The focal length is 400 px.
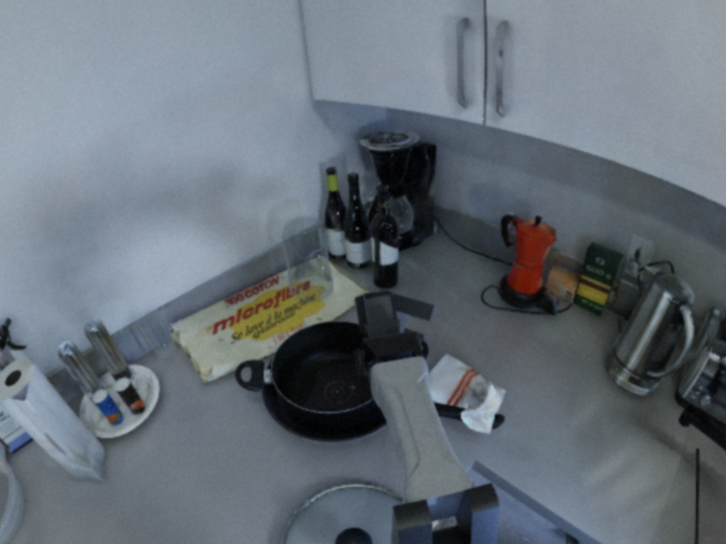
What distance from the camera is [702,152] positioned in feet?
1.491

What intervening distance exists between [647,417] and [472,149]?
2.874 feet

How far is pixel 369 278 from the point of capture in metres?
1.176

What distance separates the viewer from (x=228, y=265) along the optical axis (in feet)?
3.532

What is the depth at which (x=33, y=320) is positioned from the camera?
69.2 cm

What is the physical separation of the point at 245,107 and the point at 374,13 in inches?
15.73

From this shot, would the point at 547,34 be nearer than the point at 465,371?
Yes

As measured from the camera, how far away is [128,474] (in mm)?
647

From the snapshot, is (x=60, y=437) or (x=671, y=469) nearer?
(x=60, y=437)

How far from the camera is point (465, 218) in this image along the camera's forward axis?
1.263m

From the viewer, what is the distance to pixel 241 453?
70.8cm

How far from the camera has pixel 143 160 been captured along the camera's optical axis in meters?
0.787

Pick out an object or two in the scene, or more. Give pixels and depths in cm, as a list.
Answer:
- wine bottle (382, 243): 104.3 cm
- red moka pot (525, 265): 97.7 cm

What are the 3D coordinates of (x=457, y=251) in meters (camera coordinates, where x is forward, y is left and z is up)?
(1.279, -0.311, 0.069)

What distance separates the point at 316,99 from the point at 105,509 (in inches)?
45.07

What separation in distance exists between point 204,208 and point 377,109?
2.227ft

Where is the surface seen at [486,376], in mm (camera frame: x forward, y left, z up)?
(850, -283, -232)

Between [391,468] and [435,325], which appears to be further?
[435,325]
